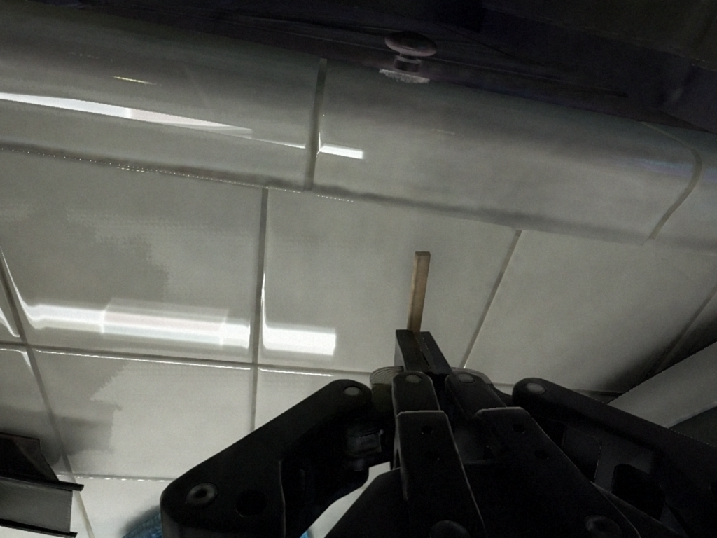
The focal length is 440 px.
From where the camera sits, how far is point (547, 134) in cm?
16.8

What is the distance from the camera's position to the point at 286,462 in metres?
0.094

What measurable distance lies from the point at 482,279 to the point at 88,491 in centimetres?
28.6

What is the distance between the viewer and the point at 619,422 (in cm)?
10.7

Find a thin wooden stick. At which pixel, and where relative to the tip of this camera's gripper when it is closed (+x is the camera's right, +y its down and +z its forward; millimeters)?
(412, 316), offset (0, -16, -10)

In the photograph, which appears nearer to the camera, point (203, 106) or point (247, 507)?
point (247, 507)

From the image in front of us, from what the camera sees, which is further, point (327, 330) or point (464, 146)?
point (327, 330)

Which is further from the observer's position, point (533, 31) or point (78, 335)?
point (533, 31)

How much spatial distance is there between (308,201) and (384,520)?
127 millimetres

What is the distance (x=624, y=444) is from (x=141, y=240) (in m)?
0.184

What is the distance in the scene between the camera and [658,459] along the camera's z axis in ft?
0.319

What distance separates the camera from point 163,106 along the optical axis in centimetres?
15.3

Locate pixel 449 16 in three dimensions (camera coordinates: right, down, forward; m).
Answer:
(0.201, -0.555, 0.959)

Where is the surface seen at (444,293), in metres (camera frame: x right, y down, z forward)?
(0.041, 0.012, 0.209)

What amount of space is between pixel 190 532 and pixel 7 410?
0.236 m

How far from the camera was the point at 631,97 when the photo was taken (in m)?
0.437

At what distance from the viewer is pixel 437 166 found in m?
0.171

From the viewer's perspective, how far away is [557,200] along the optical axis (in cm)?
18.4
